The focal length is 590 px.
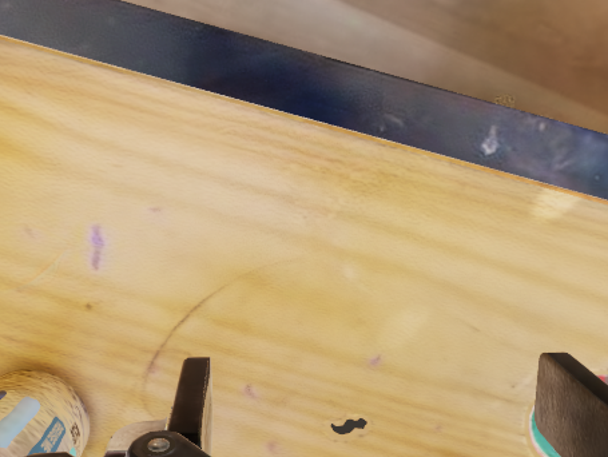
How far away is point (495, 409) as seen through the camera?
1.163 feet

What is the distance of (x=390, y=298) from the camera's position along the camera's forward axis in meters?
0.338

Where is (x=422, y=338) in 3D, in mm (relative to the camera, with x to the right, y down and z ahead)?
(67, 63, 344)

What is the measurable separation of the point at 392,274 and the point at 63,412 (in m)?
0.198

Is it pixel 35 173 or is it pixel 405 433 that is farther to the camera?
pixel 405 433

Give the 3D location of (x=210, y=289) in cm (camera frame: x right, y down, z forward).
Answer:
(-5.3, 3.5, 33.5)

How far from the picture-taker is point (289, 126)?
12.43 inches

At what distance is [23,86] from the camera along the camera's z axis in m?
0.308

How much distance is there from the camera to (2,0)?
79.7 centimetres

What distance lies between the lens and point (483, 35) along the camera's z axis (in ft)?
3.953

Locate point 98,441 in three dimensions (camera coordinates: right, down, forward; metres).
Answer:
(-0.125, 0.130, 0.356)

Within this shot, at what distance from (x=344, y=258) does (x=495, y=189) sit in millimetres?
89

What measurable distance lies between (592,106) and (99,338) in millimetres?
1182

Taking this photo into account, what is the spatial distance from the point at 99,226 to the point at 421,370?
0.201 meters

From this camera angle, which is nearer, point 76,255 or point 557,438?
point 557,438

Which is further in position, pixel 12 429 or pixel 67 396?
pixel 67 396

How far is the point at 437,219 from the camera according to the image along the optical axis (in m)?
0.329

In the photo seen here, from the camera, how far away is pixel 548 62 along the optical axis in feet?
3.998

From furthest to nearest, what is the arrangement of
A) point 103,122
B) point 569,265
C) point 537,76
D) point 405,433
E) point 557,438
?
point 537,76 → point 405,433 → point 569,265 → point 103,122 → point 557,438

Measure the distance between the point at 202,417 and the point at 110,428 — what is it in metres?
0.264

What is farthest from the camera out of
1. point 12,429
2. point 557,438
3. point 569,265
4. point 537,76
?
point 537,76

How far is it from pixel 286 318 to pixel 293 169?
0.086 meters

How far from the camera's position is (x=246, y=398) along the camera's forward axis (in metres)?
0.351
